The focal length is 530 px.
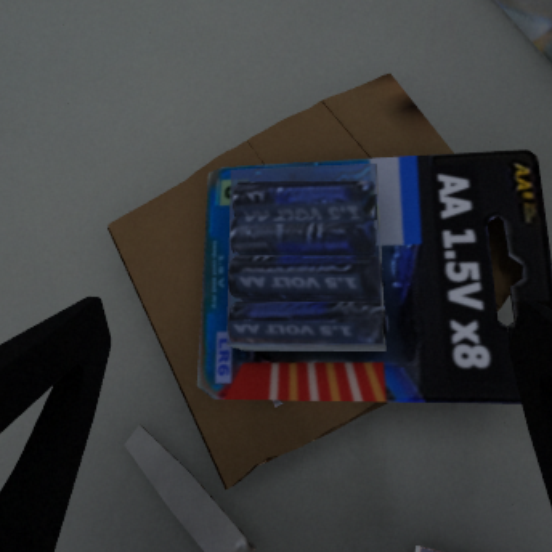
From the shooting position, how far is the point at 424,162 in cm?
19.5

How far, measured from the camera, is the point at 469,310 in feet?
0.607

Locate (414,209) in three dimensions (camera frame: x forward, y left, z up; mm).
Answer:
(193, -51, 25)

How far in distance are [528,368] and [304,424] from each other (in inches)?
3.81

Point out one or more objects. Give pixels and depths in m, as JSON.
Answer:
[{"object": "battery blister pack", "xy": [405, 304], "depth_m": 0.189}, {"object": "small white strip", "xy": [180, 490], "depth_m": 0.227}, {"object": "brown cardboard", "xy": [246, 437], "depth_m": 0.193}]

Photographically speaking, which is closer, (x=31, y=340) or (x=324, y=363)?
(x=31, y=340)

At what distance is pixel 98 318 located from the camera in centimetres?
11.5

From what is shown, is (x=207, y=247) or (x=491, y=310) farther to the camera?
(x=207, y=247)

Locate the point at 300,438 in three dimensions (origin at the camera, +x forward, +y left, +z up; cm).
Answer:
(18.9, -0.9, -5.6)

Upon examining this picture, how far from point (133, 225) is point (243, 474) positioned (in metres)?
0.103

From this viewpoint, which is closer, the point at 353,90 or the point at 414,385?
the point at 414,385

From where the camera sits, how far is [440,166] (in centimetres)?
19.4

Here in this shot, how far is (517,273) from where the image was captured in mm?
199

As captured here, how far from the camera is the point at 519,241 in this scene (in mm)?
185

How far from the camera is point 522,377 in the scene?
0.367 ft

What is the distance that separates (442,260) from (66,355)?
0.134 metres

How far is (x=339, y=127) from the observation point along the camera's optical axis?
0.688ft

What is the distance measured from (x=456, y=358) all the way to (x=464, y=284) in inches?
1.01
